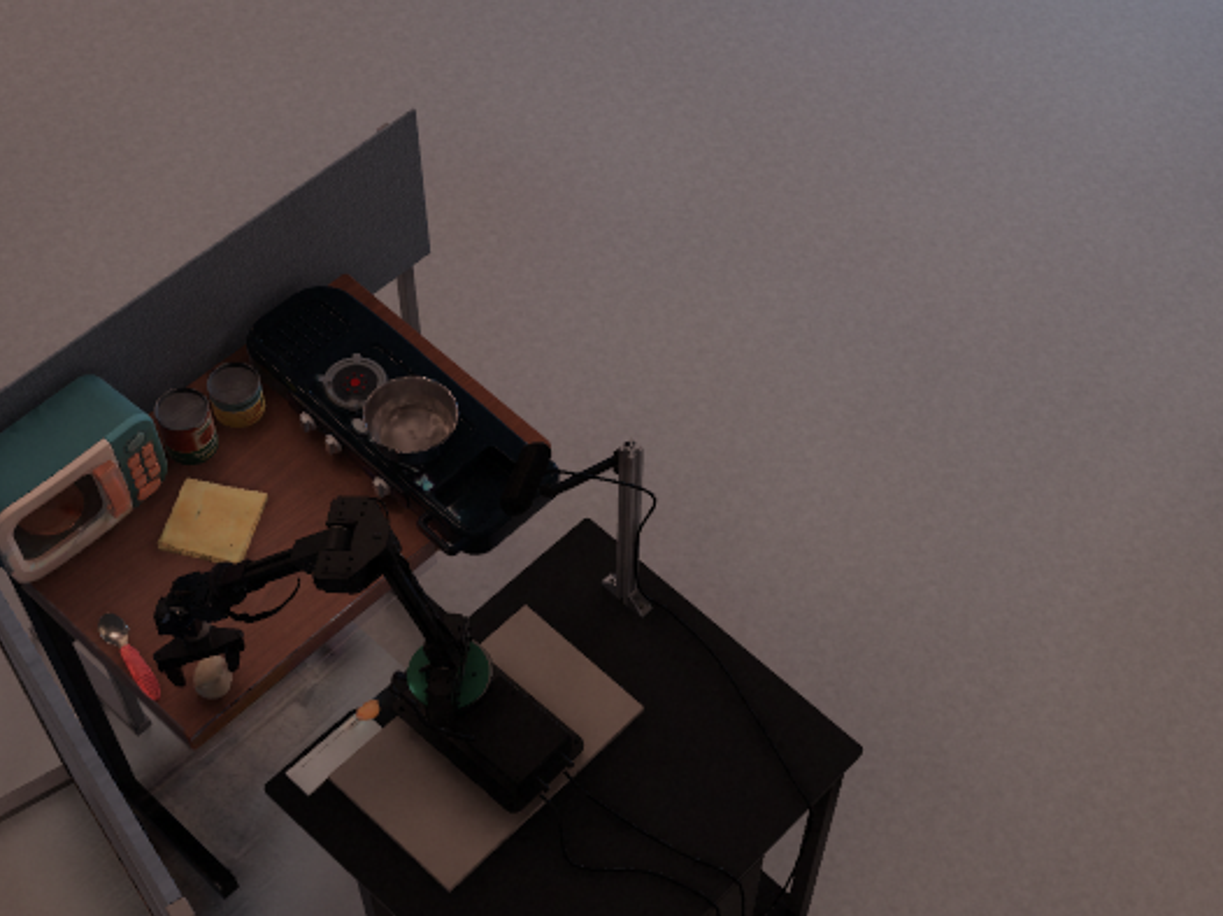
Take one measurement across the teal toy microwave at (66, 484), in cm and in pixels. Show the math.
True size ≈ 17.7 cm
Opposite edges: (19, 418), (101, 534)
Size in pixels = √((101 − 19)² + (534 − 418)²) = 142 px
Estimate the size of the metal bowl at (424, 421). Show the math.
True size ≈ 11.8 cm
Opposite edges: (362, 420), (458, 420)
Size in pixels = 458 − 362 = 96 px
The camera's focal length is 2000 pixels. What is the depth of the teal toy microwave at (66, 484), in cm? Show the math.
Distance from the camera = focal length × true size / size in pixels = 2000 × 17.7 / 142 = 249.3 cm
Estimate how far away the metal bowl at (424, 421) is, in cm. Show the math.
Distance from the camera = focal length × true size / size in pixels = 2000 × 11.8 / 96 = 245.8 cm
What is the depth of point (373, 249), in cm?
276.4
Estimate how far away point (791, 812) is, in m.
2.385
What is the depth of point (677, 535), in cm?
339.9
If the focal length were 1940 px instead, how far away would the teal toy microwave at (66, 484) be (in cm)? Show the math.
Distance from the camera = focal length × true size / size in pixels = 1940 × 17.7 / 142 = 241.8 cm
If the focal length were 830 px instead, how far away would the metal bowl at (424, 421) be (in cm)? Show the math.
Distance from the camera = focal length × true size / size in pixels = 830 × 11.8 / 96 = 102.0 cm
